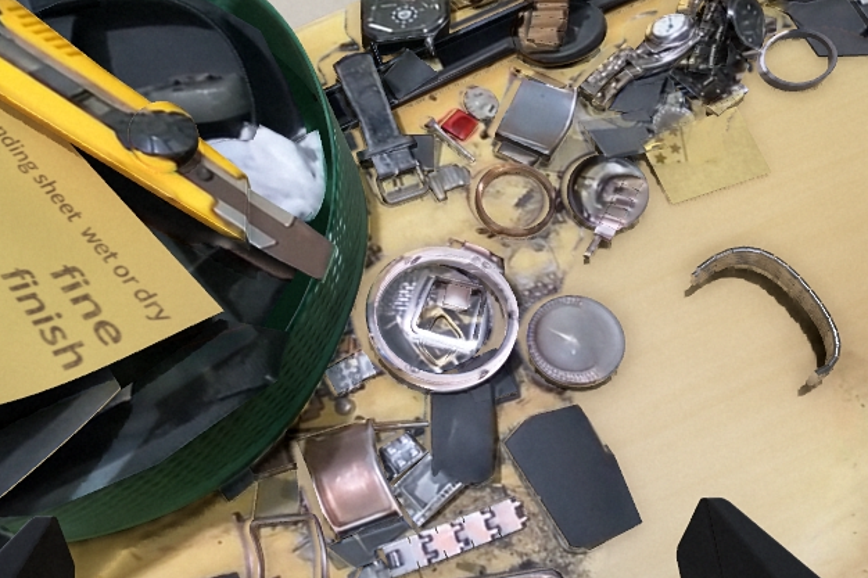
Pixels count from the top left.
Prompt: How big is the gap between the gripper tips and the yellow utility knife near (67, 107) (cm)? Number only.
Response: 23.6

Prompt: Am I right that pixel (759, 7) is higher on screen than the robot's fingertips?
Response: yes

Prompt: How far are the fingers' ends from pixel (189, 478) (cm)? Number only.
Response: 19.5

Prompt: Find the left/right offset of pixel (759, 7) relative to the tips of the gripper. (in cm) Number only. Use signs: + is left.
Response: -19.2

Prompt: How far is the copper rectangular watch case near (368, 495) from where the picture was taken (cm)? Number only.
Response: 29.9

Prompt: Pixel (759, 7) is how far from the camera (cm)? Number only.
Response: 35.7

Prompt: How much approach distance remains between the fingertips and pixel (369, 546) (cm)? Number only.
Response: 10.9

